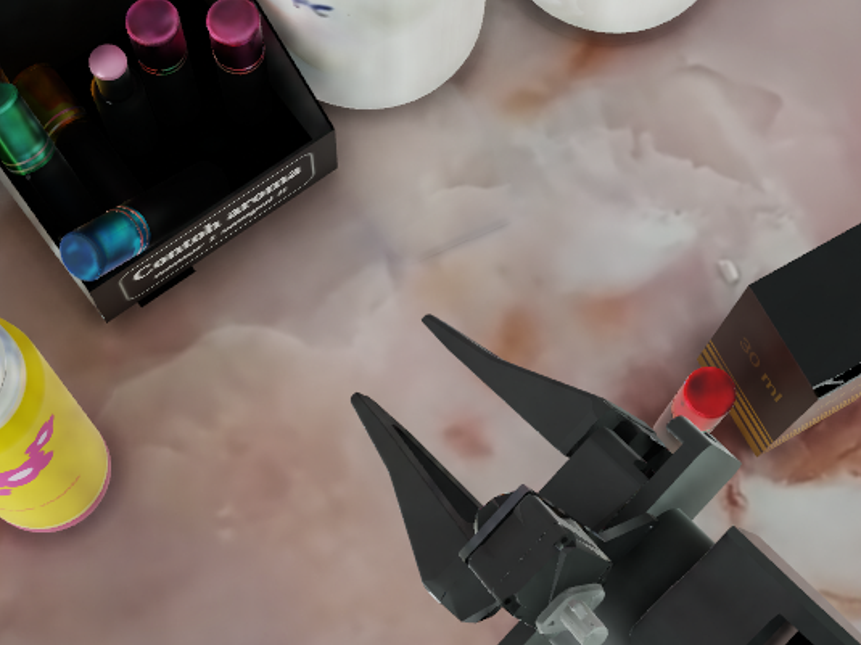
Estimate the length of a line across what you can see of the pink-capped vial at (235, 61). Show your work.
Physical span: about 1.8 cm
Edges: (217, 65), (265, 55)
Apparent span = sqrt((265 - 217)^2 + (65 - 55)^2) = 49 px
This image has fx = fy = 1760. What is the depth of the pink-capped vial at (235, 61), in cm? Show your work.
Distance from the camera = focal length * physical span / apparent span = 1760 * 1.8 / 49 = 64.7 cm
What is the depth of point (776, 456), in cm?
69.7
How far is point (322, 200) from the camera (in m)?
0.701
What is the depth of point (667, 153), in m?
0.723
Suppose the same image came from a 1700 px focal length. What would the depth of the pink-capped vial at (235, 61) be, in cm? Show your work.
Distance from the camera = focal length * physical span / apparent span = 1700 * 1.8 / 49 = 62.4 cm
